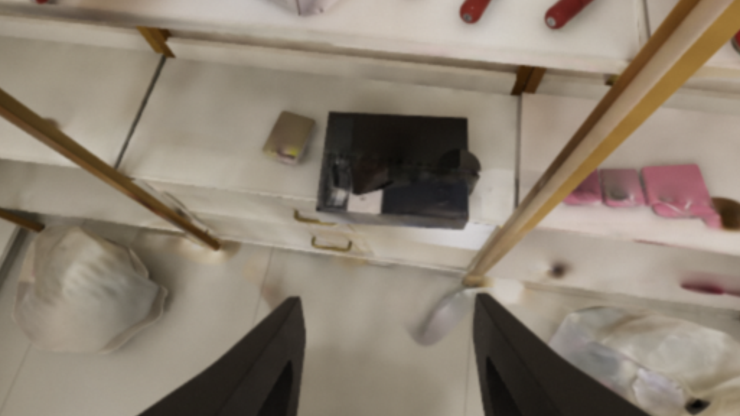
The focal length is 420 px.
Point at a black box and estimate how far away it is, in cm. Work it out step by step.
Position in the image: (416, 162)
Edges: (321, 165), (480, 174)
Apparent size = sqrt((480 - 321)^2 + (174 - 165)^2) = 159 px
Physical size: about 30.0 cm
Depth = focal length * physical size / apparent size = 420 * 30.0 / 159 = 79.2 cm
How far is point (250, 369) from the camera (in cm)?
7.0
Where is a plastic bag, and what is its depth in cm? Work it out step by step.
Position in the image: (68, 305)
Edges: (18, 279), (162, 306)
Apparent size = sqrt((162 - 18)^2 + (306 - 279)^2) = 147 px
Physical size: about 42.9 cm
Depth = focal length * physical size / apparent size = 420 * 42.9 / 147 = 122.6 cm
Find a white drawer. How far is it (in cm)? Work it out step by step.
Position in the image: (244, 228)
Edges: (203, 222), (471, 259)
Apparent size = sqrt((471 - 203)^2 + (259 - 222)^2) = 271 px
Physical size: about 75.9 cm
Depth = focal length * physical size / apparent size = 420 * 75.9 / 271 = 117.6 cm
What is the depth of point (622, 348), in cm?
104.3
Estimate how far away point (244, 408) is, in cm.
6.7
